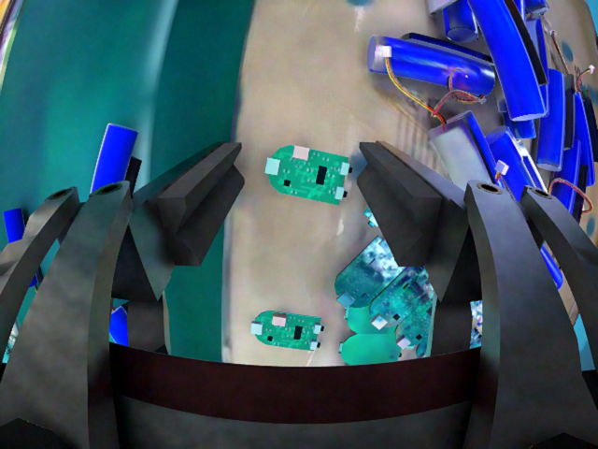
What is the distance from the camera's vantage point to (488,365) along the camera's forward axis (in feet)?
0.049

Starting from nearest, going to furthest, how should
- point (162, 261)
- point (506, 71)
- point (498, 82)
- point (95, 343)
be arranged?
point (95, 343) < point (162, 261) < point (506, 71) < point (498, 82)

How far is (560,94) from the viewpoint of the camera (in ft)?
0.310

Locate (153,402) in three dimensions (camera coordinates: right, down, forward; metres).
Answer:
(-0.011, 0.014, 0.015)

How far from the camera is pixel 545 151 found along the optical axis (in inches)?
4.28

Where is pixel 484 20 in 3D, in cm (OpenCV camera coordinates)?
(8.7, -9.5, 7.6)

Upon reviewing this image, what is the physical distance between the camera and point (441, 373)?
18 mm

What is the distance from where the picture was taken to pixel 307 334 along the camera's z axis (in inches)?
5.71

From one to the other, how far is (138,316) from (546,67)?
215mm

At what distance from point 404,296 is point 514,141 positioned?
0.104 metres

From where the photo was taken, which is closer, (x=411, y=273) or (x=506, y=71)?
(x=506, y=71)

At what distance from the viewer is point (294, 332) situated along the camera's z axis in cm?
14.4

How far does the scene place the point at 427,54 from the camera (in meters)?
0.096

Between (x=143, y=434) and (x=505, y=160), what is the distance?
0.161 metres

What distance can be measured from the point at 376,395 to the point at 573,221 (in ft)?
0.168

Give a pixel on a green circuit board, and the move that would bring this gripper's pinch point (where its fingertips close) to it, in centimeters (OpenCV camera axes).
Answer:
[287, 170], offset (-0.6, 0.3, 1.1)

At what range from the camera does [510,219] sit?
0.032 m

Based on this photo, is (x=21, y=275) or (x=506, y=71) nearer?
(x=21, y=275)
